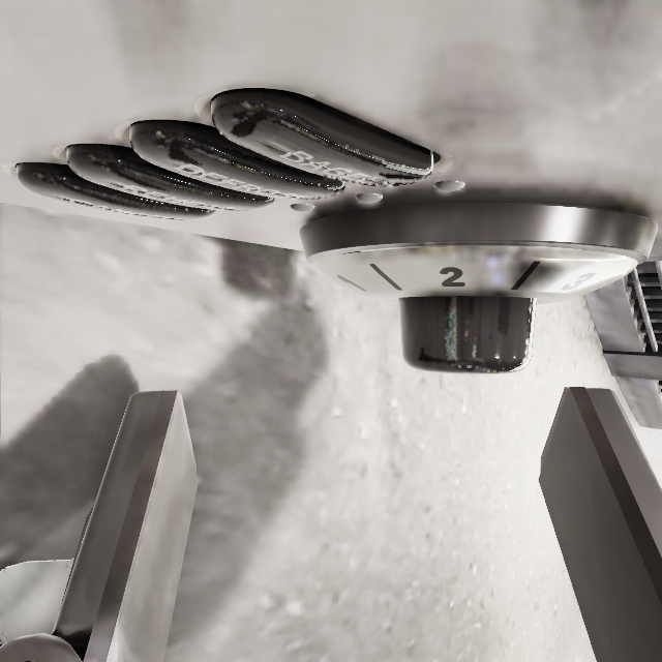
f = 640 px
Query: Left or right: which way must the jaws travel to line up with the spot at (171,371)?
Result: left
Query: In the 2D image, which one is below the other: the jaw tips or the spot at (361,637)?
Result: the spot at (361,637)
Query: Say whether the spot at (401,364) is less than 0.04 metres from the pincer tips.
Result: no
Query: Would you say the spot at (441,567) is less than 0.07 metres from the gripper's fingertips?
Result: no
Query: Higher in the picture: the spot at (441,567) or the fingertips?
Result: the fingertips
